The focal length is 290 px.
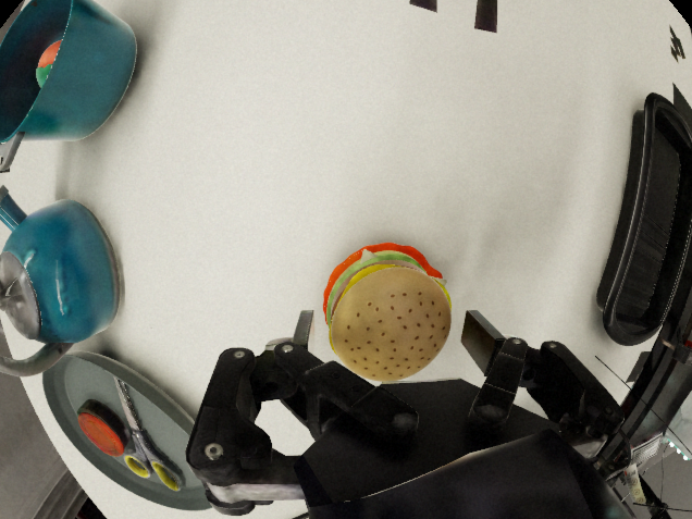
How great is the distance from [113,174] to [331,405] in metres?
0.22

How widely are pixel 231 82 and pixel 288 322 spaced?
6.70 inches

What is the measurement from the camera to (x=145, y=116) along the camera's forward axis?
6.25 inches

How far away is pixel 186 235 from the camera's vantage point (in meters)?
0.18

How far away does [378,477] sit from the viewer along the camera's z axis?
5.6 cm

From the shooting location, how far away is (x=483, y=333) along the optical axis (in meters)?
0.13

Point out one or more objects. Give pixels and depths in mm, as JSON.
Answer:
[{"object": "teal kettle", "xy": [82, 301], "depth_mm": 148}, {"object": "black baking tray", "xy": [668, 213], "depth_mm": 184}, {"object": "kettle lid", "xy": [19, 285], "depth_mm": 108}, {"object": "scissors", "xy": [138, 435], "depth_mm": 221}, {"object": "teal pot", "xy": [83, 75], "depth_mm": 100}, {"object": "hamburger toy", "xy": [396, 284], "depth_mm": 138}]

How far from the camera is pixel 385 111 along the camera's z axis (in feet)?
0.55

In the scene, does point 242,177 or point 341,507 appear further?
point 242,177

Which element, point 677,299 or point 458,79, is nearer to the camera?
point 458,79

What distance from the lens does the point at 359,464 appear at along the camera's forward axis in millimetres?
60

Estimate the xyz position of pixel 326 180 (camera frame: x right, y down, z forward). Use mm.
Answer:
(-12, -49, 177)

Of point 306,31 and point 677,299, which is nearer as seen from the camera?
point 306,31

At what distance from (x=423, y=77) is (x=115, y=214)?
0.24 metres

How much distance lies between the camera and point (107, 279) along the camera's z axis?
17.1 cm

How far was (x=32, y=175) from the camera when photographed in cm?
15.8

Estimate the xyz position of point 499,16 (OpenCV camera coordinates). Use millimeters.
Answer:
(113, -184, 145)

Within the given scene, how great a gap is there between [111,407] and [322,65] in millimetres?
380
